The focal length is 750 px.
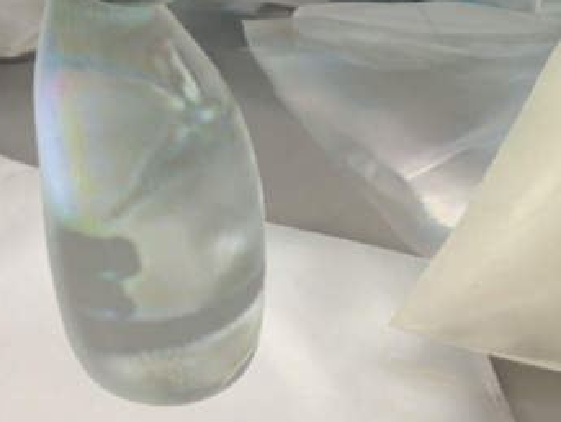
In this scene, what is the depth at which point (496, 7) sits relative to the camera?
0.536m

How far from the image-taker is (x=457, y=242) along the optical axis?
28.1cm

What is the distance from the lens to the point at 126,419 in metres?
0.272

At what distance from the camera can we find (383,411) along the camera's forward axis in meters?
0.273

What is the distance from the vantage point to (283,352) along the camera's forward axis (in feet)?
0.969

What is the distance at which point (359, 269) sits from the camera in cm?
33.3
